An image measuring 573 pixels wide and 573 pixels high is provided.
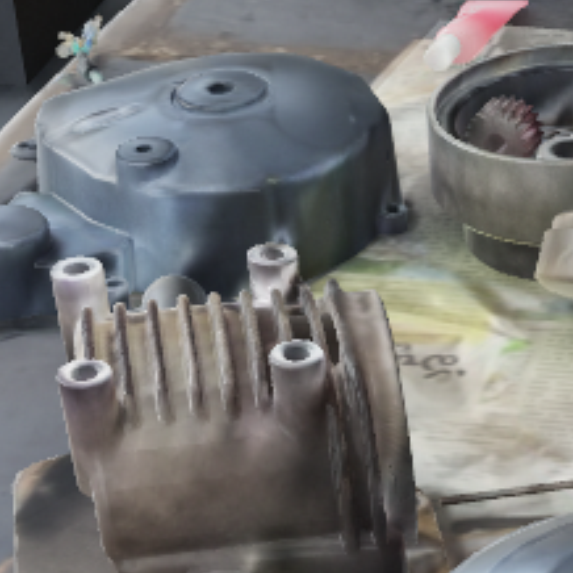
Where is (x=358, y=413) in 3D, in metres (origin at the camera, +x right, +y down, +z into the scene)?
(0.021, 0.037, 0.691)

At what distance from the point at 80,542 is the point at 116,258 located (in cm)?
20.3

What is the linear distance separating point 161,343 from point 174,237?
22.5 centimetres

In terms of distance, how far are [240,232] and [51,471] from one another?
0.174 metres

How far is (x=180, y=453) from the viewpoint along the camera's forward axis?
27.11 inches

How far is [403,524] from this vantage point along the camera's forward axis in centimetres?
70.5

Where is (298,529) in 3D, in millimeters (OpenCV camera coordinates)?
(4, 72, 697)

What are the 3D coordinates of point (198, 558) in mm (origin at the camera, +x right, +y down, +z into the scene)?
(-26, 80, 696)

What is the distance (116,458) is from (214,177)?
256mm

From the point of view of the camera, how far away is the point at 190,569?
0.696 m

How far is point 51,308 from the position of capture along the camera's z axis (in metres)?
0.934

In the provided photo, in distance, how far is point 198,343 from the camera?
71.6cm

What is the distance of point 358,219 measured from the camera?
958 millimetres

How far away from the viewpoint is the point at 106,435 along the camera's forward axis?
2.251 ft

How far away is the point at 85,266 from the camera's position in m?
0.743

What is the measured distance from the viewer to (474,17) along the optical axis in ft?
3.688

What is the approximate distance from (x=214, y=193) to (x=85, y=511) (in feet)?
0.637

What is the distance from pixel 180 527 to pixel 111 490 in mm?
23
